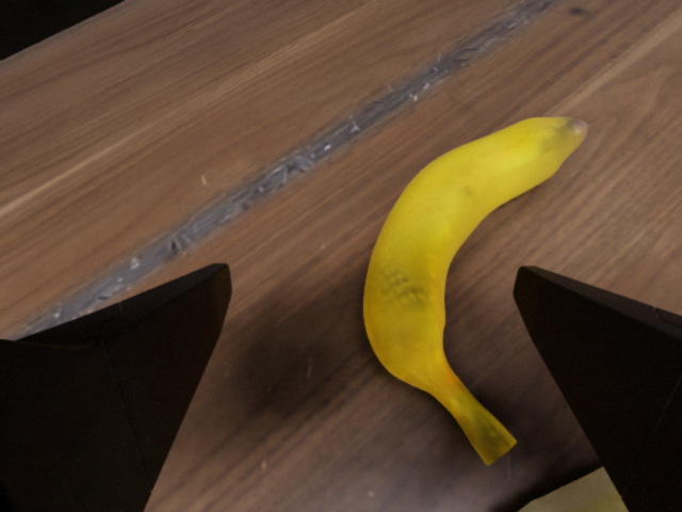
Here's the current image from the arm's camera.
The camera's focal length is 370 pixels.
Please give distance of point (293, 76) from point (450, 25). Report lengths in centimeters. A rough figure will do. Leave out the unit. Answer: 12
For this photo, is point (496, 436) or the yellow banana near (428, 200) closer to the camera? Answer: point (496, 436)
Work out how far the yellow banana near (428, 200) is from point (311, 294). Report lengths in centimeters. A rough figure will do. Leave out the unit. Answer: 7
So how far away from us is point (213, 150) in this picture (centimeters)? A rough figure will do. Leave out the unit. Answer: 24
How far away does point (311, 294) sit from the point where this was shot (centimeters)? A rough figure will do. Leave out the unit. Answer: 18
Depth estimate for point (450, 25), please. Report lengths in centimeters. A rough figure will do. Leave out the unit. Answer: 27
How far into the scene is point (293, 76), counting from the camera (centimeters)? A rough figure will do. Leave out the unit. Answer: 26
please estimate depth for point (339, 443)
Report lengths in centimeters. A rough figure will do. Leave out the unit. Answer: 15
